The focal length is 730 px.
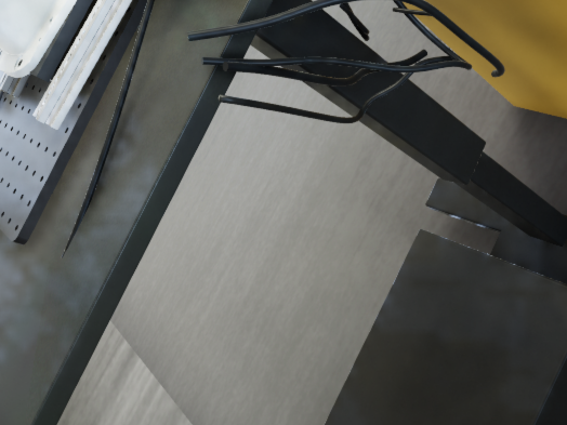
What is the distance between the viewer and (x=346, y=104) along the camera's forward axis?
0.759m

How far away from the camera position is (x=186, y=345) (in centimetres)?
220.4

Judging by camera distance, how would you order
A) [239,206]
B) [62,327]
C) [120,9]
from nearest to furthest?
1. [62,327]
2. [120,9]
3. [239,206]

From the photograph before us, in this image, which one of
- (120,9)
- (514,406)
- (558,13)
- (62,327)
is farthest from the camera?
(514,406)

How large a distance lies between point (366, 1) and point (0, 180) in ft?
5.454

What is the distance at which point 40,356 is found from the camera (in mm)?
569

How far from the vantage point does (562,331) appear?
1.142m

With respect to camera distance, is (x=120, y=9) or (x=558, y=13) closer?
(x=120, y=9)

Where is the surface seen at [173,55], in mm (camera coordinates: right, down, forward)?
(-91, -130, 603)

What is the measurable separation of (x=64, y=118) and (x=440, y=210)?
1.045m

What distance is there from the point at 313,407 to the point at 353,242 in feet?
1.377

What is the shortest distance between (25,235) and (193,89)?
0.235m

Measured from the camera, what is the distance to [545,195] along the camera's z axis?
149.3cm

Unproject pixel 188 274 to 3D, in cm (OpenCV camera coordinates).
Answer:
(-30.3, 19.8, 234.3)

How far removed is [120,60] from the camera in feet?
2.238

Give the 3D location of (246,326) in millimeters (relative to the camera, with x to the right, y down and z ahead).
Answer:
(-104, 318, 2036)

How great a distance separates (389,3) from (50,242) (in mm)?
1699

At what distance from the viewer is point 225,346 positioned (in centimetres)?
206.7

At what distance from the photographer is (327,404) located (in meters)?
1.709

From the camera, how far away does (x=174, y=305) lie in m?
2.333

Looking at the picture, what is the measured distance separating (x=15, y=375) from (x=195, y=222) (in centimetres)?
185.1

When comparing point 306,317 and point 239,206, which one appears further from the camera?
point 239,206

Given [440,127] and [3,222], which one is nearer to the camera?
[3,222]
